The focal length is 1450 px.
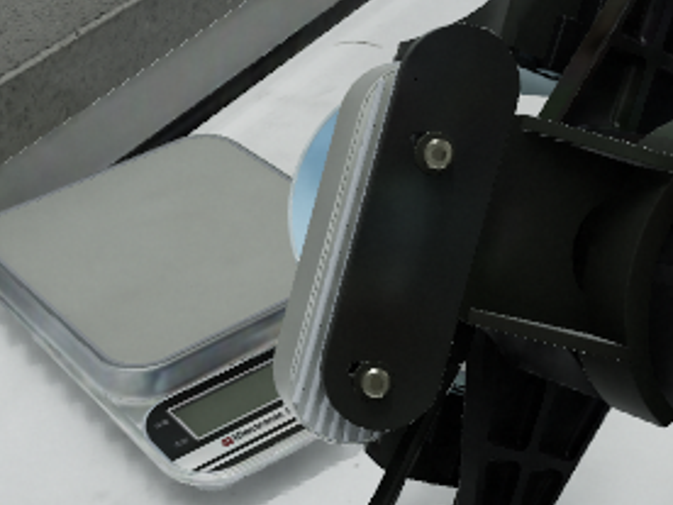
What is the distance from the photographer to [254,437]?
0.54m

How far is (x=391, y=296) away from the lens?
0.912 ft

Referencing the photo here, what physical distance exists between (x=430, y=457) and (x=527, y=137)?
0.11 meters

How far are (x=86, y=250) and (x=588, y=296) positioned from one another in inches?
14.16

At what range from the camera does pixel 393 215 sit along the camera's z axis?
0.907 ft

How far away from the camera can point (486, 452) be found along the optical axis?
13.53 inches

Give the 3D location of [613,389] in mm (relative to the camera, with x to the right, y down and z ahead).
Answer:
(57, 28, 305)

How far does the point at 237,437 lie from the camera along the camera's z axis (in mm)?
542

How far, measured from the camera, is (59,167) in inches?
27.86

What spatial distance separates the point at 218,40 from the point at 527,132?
52.7cm

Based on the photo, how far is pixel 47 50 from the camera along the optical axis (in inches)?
25.67

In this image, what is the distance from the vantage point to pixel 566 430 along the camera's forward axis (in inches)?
14.25

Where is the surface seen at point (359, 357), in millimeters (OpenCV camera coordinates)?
(4, 20, 278)

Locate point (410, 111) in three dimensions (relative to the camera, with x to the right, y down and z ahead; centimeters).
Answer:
(1.4, -2.7, 27.5)

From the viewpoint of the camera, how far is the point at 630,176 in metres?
0.30
